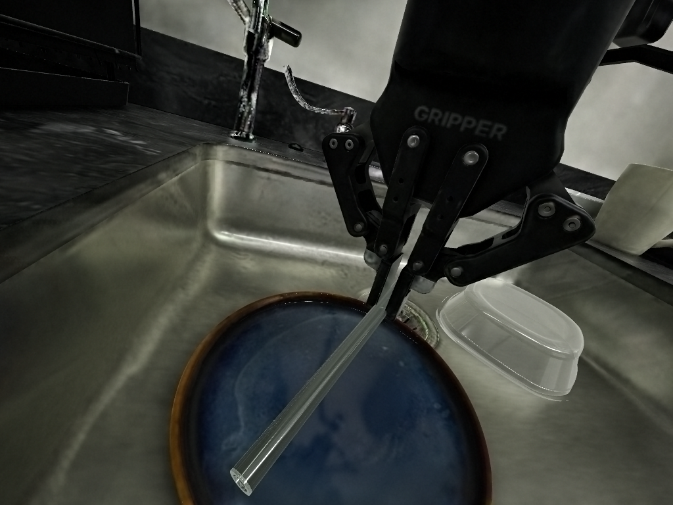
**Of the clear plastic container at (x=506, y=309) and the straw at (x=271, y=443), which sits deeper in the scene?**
clear plastic container

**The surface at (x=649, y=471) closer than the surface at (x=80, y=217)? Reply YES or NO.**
NO.

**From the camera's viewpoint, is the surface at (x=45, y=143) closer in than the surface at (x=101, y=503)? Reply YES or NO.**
NO.

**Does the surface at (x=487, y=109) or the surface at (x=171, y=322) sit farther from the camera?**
surface at (x=171, y=322)

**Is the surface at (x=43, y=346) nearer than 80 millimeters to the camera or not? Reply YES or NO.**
NO.

